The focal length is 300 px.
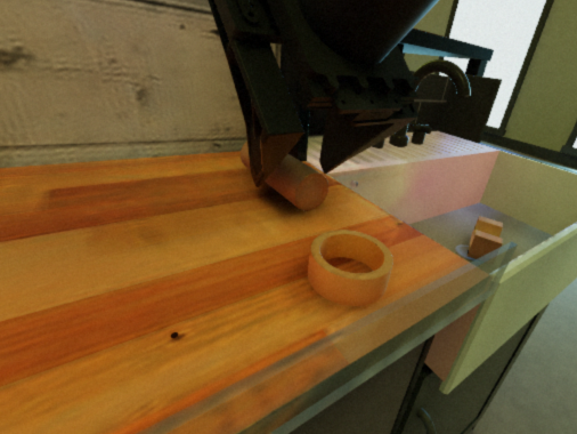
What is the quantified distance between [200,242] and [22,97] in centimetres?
17.4

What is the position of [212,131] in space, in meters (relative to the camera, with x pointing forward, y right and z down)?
(0.300, -0.069, -0.084)

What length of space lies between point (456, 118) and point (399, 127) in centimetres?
38.3

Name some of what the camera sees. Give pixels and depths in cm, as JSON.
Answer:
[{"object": "wooden ring", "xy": [350, 288], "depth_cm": 13.2}, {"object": "long pale wooden cylinder", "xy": [297, 190], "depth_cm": 19.9}]

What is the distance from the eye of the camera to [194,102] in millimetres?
280

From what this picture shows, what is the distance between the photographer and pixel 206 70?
10.68 inches

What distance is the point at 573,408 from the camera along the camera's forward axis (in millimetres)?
621

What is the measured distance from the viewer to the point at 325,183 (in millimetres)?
210

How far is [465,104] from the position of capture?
0.46 meters

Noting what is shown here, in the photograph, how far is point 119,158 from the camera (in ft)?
0.90

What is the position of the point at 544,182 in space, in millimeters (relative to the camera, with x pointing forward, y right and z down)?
(384, 369, -50)

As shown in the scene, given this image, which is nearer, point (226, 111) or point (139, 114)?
point (139, 114)

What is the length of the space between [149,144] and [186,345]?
213 mm

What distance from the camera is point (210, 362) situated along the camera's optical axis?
0.11m

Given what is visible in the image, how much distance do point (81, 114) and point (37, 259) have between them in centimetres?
14.0

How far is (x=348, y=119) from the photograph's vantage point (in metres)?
0.16

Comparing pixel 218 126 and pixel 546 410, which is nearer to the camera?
pixel 218 126

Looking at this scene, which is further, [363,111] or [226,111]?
[226,111]
